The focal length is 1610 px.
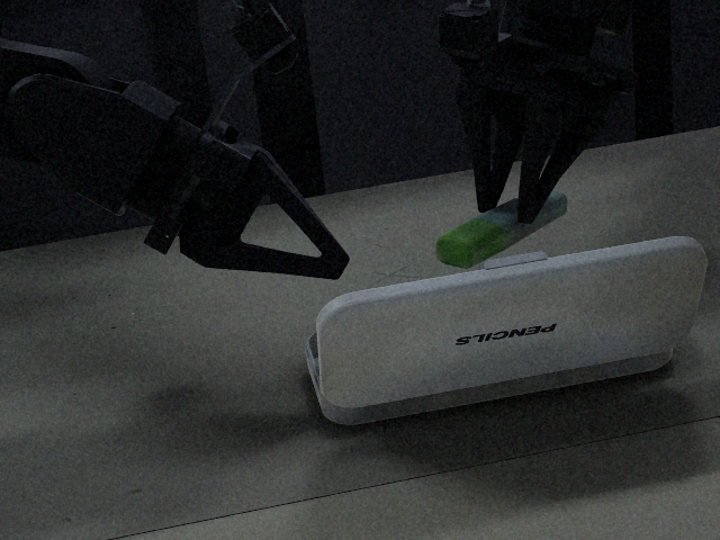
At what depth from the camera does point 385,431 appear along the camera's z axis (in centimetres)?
86.5

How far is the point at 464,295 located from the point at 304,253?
0.998 ft

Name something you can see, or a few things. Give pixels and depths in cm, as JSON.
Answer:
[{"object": "white pencil case", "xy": [644, 297], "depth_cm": 83.0}]

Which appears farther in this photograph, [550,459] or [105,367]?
[105,367]

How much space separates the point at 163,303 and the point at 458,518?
1.067 ft

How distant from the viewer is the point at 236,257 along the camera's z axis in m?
0.879

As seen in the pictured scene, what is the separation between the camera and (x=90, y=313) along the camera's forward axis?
1.037 metres

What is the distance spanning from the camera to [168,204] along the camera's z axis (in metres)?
0.840

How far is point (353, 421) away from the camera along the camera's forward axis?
0.870 m

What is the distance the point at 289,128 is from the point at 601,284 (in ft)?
2.361

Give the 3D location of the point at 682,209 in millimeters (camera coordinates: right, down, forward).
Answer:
(217, -41, 1088)

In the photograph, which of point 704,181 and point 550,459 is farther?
point 704,181

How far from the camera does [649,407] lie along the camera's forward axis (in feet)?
2.816

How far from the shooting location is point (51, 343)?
1003 mm

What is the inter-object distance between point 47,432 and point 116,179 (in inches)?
6.07

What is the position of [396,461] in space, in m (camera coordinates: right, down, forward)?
(0.019, 0.099, 0.836)

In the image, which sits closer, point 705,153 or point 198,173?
point 198,173

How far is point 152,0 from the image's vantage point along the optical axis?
4.663ft
